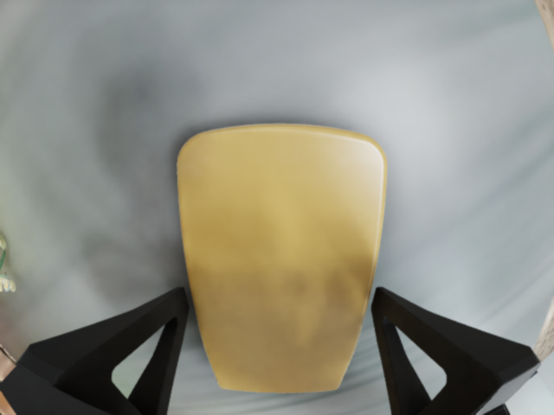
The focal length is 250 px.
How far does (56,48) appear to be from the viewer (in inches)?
2.88

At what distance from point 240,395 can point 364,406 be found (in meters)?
0.119

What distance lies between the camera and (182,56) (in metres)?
0.080

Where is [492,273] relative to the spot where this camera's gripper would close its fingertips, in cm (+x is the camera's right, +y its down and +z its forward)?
(13.9, 0.0, 0.8)

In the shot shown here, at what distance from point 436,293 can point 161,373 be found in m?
0.147

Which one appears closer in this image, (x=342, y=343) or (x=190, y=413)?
(x=342, y=343)

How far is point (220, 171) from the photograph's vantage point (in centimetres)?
8.0

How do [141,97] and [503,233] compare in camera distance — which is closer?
[141,97]

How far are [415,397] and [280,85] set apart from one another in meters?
0.131

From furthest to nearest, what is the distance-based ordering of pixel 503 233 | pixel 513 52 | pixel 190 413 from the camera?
pixel 190 413 > pixel 503 233 > pixel 513 52

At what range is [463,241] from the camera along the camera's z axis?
10.8 cm

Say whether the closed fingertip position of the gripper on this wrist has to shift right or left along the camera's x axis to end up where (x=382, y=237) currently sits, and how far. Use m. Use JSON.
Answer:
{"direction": "right", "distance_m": 0.046}

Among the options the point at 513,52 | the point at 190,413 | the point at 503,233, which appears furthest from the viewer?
the point at 190,413

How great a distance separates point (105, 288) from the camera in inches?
4.88

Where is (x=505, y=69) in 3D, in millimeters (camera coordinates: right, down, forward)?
(113, -68, 74)

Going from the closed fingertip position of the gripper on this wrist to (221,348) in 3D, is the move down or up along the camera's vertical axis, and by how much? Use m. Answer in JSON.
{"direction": "down", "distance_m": 0.029}

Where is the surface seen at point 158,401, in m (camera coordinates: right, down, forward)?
(-0.046, 0.075, 0.069)

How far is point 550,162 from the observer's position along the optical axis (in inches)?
3.48

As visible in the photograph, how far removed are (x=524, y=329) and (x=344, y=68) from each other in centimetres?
30.1

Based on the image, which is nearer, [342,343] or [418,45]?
[418,45]

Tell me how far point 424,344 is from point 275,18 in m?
0.123

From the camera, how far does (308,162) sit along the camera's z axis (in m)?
0.079

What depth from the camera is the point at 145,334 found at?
0.231 ft

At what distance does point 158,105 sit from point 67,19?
0.080 meters

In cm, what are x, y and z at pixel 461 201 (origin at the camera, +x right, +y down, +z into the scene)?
(9.0, -0.3, 10.0)

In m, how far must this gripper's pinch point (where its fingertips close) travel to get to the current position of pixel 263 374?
0.053

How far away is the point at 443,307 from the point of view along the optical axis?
12.5 cm
